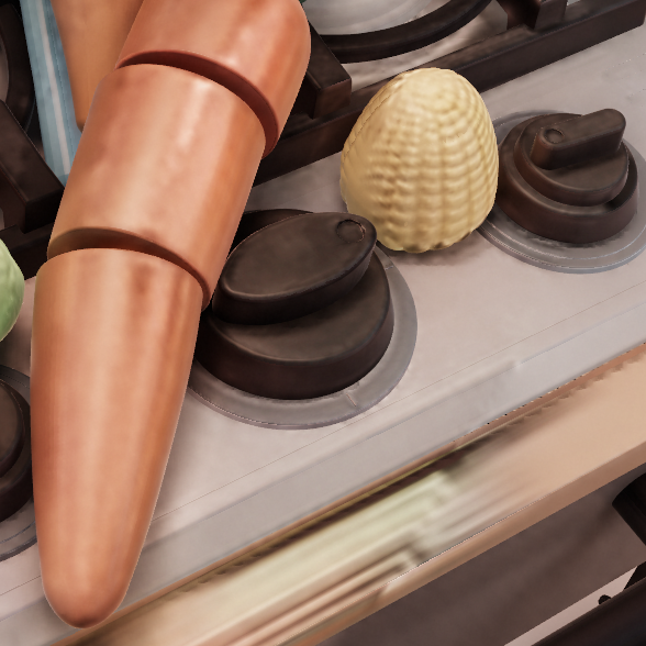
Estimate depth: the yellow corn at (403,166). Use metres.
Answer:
0.413
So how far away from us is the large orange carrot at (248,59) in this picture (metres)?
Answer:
0.391
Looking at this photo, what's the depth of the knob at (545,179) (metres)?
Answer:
0.433
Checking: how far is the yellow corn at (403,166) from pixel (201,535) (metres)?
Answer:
0.093
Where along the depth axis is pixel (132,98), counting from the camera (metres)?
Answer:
0.384
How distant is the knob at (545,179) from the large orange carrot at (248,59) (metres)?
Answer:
0.080
